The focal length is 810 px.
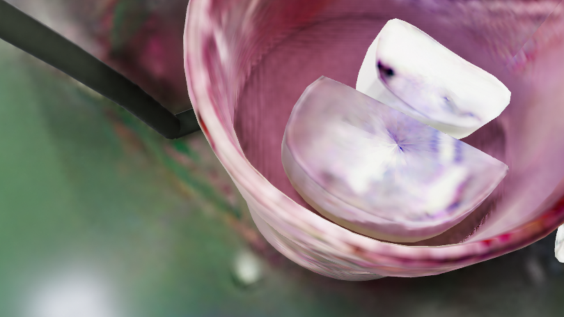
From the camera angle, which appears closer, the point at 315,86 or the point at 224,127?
the point at 224,127

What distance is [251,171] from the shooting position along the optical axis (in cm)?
46.4

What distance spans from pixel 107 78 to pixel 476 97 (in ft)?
0.89

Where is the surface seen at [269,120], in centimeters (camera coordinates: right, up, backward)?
(-1.0, 3.0, -63.7)

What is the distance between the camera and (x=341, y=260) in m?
0.49

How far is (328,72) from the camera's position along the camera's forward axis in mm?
655

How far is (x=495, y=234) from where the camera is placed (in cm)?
47.2

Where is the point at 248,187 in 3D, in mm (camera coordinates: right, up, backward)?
(-19, -17, -465)

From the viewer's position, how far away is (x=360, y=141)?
55.7cm

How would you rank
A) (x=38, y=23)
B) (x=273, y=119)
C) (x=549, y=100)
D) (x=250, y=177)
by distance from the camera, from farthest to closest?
(x=273, y=119) > (x=549, y=100) > (x=38, y=23) > (x=250, y=177)

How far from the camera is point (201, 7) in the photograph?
1.605ft

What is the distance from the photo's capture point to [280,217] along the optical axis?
466 mm

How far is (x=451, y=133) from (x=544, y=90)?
74 millimetres

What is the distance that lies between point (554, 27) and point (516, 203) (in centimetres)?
12.7

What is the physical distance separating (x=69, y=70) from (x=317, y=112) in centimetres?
17.5

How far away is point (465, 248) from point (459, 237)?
6.28 inches

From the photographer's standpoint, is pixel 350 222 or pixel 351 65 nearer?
pixel 350 222

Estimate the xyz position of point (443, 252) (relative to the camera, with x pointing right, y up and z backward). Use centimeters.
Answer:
(9.1, -5.3, -45.8)

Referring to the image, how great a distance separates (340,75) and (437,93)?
0.343 feet

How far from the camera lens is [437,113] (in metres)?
0.57

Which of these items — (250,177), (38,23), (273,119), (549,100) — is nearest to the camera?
(250,177)

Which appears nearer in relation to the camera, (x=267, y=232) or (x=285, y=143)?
(x=285, y=143)

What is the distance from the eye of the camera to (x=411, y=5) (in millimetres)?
653
